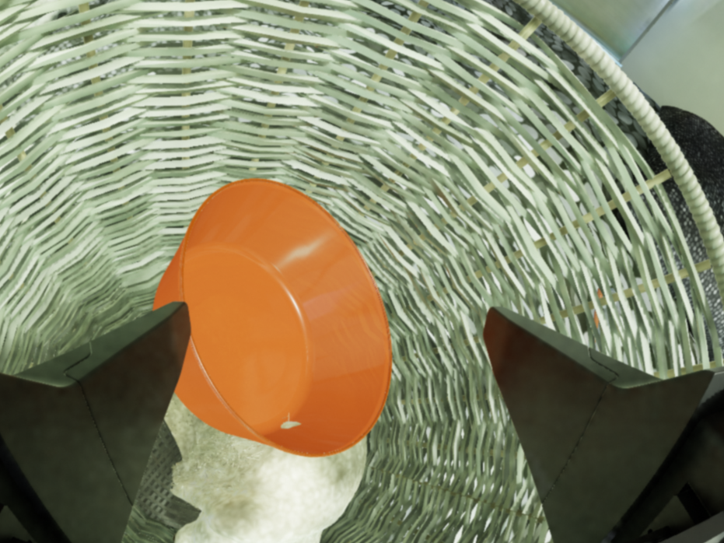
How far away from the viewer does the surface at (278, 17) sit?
0.112m
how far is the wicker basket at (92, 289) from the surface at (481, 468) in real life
0.217m
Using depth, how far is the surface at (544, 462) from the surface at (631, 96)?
0.114m
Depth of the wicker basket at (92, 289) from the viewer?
0.179m
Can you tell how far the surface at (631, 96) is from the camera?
0.106m
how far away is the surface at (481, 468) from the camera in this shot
0.174m
